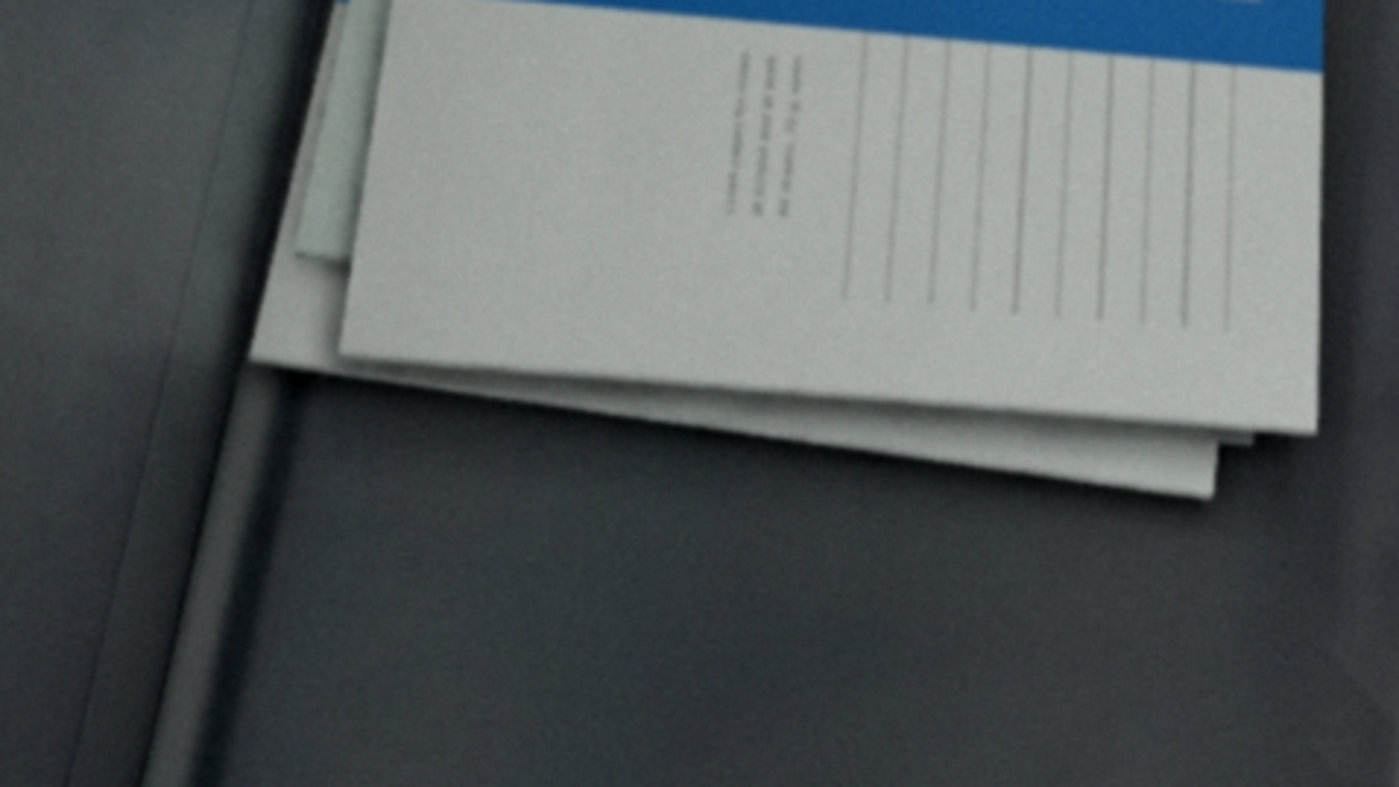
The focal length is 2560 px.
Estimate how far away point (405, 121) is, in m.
0.659
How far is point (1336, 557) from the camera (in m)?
0.668
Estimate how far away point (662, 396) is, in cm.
65.5
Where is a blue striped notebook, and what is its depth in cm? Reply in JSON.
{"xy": [1022, 33], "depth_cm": 68.7}
